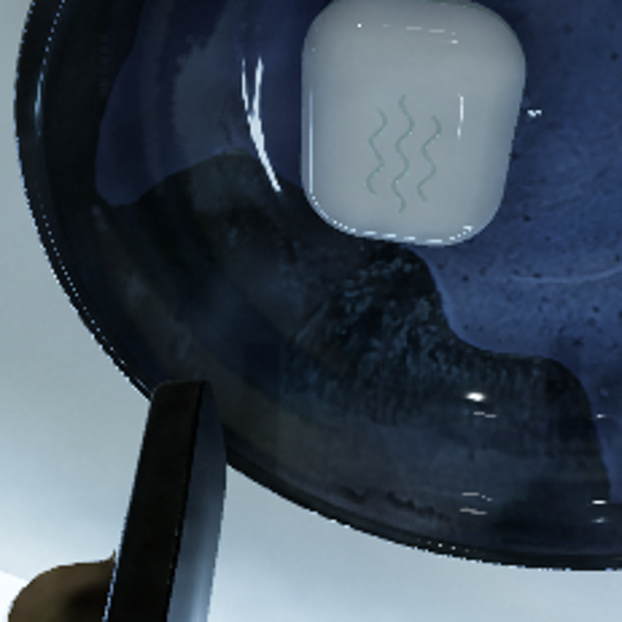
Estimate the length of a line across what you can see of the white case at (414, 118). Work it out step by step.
Physical size ≈ 4.5 cm
Edge pixels: (301, 104), (516, 131)
Apparent size = √((516 − 301)² + (131 − 104)²) = 217 px
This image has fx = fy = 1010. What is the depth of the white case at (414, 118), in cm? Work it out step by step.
Distance from the camera = focal length × physical size / apparent size = 1010 × 4.5 / 217 = 20.9 cm
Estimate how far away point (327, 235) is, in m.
0.244
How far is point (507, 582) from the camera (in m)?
0.374
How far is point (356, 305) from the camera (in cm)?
25.4
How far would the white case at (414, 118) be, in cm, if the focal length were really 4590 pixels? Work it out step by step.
Distance from the camera = focal length × physical size / apparent size = 4590 × 4.5 / 217 = 95.2 cm
